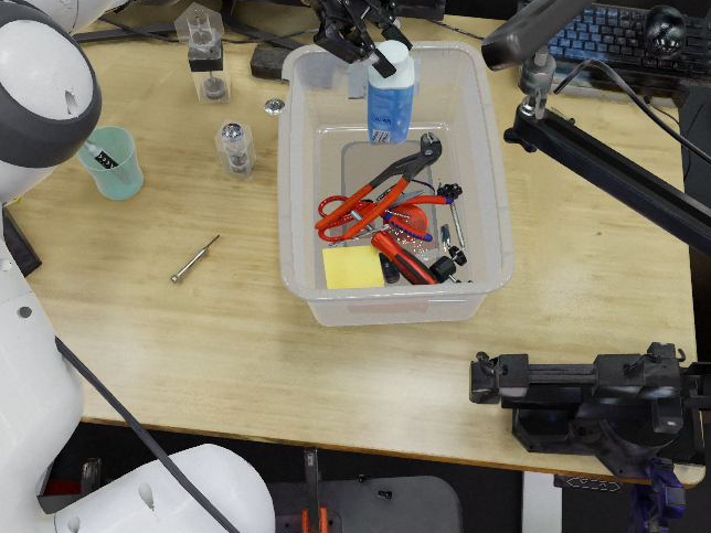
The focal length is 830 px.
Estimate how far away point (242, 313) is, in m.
1.093
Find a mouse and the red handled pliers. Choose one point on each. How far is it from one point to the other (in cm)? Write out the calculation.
Mouse: at (668, 35), depth ~ 122.8 cm
Red handled pliers: at (410, 166), depth ~ 119.1 cm
Gap across the image ~ 42.9 cm
Depth gap = 122.8 - 119.1 = 3.7 cm
Total distance = sqrt(gap across the image**2 + depth gap**2) = sqrt(42.9**2 + 3.7**2) = 43.1 cm
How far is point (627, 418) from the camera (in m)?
0.987
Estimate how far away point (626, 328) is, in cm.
110.0
